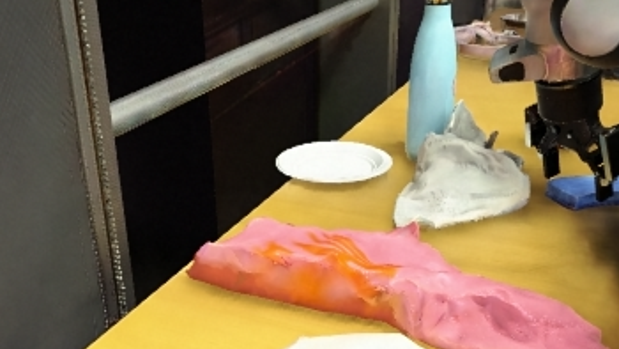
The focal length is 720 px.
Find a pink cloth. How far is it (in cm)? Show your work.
Location: (430, 302)
Endpoints: (238, 232), (601, 334)
Span in pixels = √((601 - 238)² + (334 - 232)²) = 377 px
Actual span ≈ 36.0 cm
Depth = focal length · actual span / span in pixels = 720 · 36.0 / 377 = 68.8 cm
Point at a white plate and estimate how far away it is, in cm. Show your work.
Location: (351, 162)
Endpoints: (276, 162), (392, 162)
Span in pixels = 392 - 276 = 116 px
Actual span ≈ 17.3 cm
Depth = focal length · actual span / span in pixels = 720 · 17.3 / 116 = 107.4 cm
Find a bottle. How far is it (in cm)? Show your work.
Location: (430, 116)
Endpoints: (408, 81), (456, 84)
Span in pixels = √((456 - 408)² + (84 - 81)²) = 48 px
Actual span ≈ 6.8 cm
Depth = focal length · actual span / span in pixels = 720 · 6.8 / 48 = 102.0 cm
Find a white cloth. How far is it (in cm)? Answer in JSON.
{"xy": [435, 197], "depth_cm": 93.7}
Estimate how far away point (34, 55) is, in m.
0.641
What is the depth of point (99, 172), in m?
0.754
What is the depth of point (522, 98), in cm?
140.6
